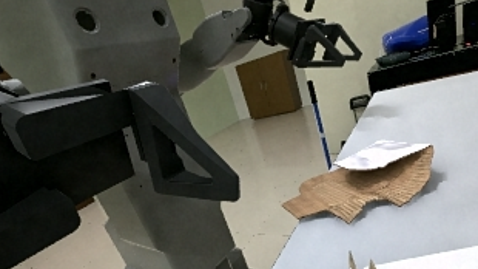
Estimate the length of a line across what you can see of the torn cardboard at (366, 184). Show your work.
True span ≈ 14.2 cm
Edge pixels: (297, 218), (433, 153)
Span in the image = √((433 - 297)² + (218 - 153)²) = 151 px
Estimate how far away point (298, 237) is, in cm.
23.7
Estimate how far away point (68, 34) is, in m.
0.35
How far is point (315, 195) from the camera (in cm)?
28.5
